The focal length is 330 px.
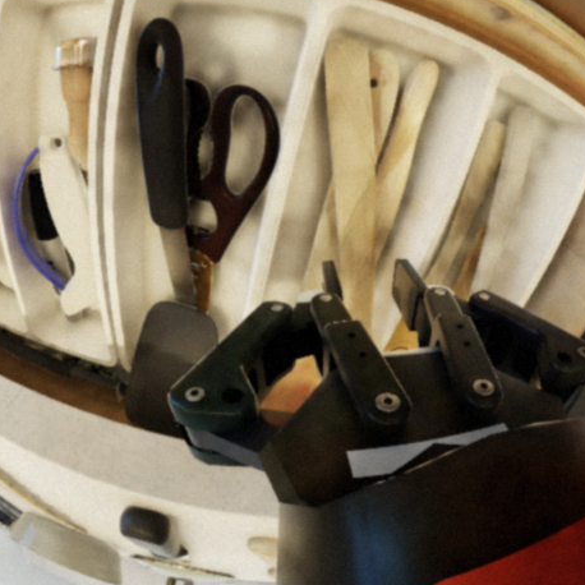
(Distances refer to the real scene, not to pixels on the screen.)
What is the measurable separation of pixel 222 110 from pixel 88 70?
0.085m

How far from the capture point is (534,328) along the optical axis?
93 mm

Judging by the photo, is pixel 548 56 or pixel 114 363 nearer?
pixel 548 56

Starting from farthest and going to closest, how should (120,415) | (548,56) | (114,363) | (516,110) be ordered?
1. (120,415)
2. (114,363)
3. (516,110)
4. (548,56)

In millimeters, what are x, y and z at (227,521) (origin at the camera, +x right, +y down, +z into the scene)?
(-35, 124, 146)

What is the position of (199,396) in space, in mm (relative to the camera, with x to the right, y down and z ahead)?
(-24, 27, 80)

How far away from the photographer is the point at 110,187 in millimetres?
154

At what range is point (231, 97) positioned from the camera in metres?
0.144

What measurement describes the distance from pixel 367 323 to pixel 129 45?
0.210m

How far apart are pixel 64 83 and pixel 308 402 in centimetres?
20.0

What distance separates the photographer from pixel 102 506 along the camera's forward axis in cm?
16.5

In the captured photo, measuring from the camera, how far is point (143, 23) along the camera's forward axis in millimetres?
113

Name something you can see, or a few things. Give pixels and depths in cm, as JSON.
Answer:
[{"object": "wooden utensil", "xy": [487, 170], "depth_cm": 17.9}, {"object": "black spatula", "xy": [159, 90], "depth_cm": 12.9}, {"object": "dark handled scissors", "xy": [210, 244], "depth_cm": 20.1}]

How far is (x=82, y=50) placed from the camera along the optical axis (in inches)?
4.54

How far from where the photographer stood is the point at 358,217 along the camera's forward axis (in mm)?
178

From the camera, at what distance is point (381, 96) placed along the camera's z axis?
154mm

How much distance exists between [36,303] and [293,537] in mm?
287
